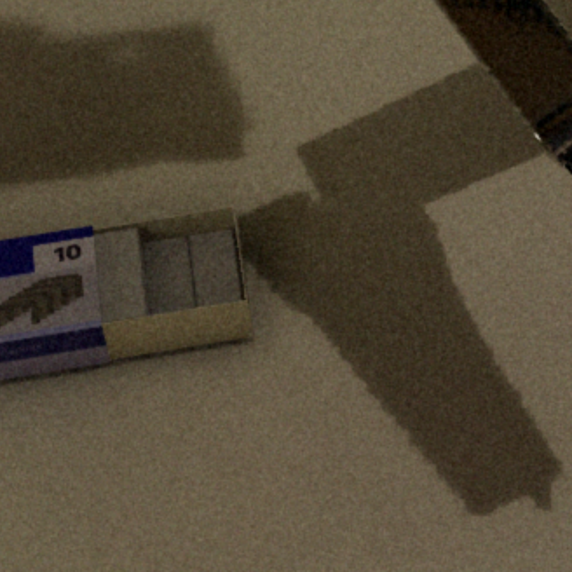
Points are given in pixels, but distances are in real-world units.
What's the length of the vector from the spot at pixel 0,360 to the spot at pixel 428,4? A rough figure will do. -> approximately 0.14 m
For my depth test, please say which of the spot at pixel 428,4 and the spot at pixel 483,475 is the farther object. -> the spot at pixel 428,4
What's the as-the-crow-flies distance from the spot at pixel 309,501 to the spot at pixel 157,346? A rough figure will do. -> approximately 0.05 m
